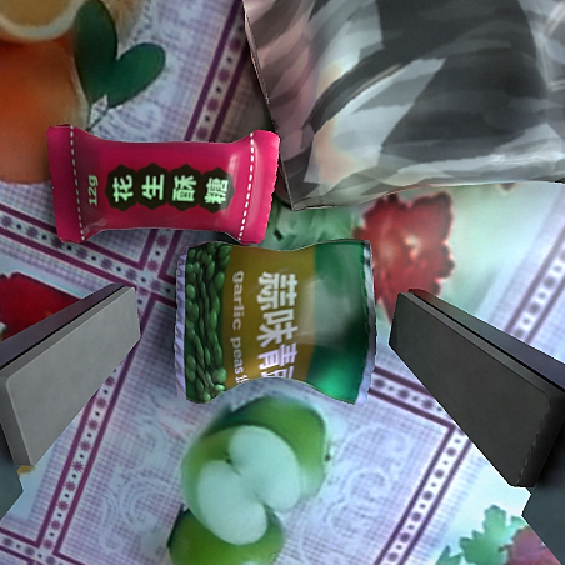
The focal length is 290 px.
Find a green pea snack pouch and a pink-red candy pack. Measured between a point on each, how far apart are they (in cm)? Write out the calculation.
Green pea snack pouch: at (315, 296), depth ~ 8.4 cm
Pink-red candy pack: at (240, 186), depth ~ 8.5 cm
Offset across the image ~ 3.8 cm
Depth offset = 8.5 - 8.4 = 0.1 cm
Straight-line distance = sqrt(offset across the image**2 + depth offset**2) = sqrt(3.8**2 + 0.1**2) = 3.8 cm
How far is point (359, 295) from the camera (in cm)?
9.0
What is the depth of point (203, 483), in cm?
11.2
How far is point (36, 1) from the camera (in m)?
0.094
